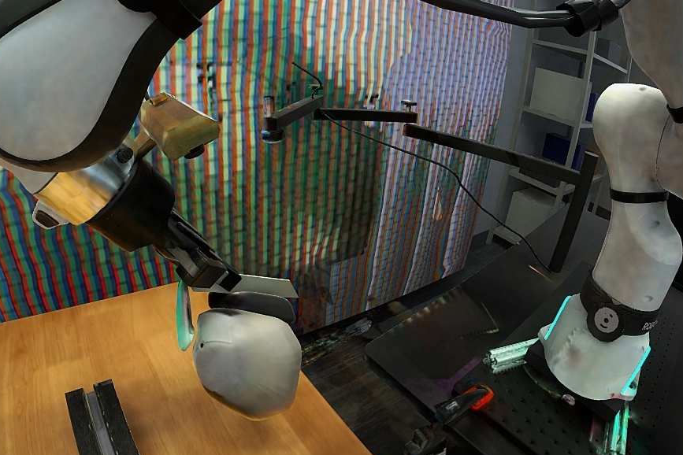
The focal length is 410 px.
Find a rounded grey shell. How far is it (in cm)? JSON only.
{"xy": [258, 384], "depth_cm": 38.6}
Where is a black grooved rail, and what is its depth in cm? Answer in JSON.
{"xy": [109, 452], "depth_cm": 38.4}
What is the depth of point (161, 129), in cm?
29.7
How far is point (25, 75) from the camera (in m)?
0.134
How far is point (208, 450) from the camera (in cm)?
45.2
